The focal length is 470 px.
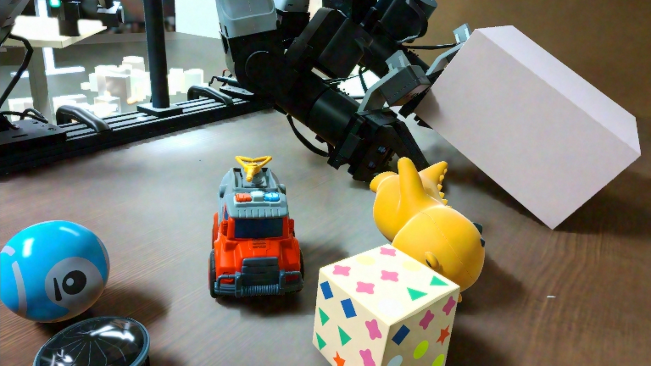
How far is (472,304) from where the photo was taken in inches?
13.33

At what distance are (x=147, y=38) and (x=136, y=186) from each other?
0.24 meters

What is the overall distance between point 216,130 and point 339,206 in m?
0.28

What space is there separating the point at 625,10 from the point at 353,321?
1.06 metres

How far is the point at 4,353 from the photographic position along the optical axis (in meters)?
0.26

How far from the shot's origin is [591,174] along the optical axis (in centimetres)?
43.2

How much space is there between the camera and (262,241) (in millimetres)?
304

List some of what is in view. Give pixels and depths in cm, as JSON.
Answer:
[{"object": "white box", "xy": [514, 98], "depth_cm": 44.6}, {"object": "blue ball", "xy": [52, 280], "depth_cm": 25.7}, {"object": "cream patterned cube", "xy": [397, 317], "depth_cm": 22.8}]

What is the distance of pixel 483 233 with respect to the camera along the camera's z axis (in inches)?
17.51

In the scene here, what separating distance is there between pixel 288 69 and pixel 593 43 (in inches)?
33.37

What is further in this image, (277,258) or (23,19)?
(23,19)

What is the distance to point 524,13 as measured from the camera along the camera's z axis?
1091 millimetres

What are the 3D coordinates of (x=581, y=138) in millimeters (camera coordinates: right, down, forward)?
(233, -41, 427)

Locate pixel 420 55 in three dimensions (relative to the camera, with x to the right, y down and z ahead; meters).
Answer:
(0.255, -0.341, 1.256)

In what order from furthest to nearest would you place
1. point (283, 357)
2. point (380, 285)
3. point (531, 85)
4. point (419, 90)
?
point (419, 90) > point (531, 85) > point (283, 357) > point (380, 285)

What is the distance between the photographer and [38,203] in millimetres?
425

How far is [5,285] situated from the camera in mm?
256

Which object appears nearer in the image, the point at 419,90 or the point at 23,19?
the point at 419,90
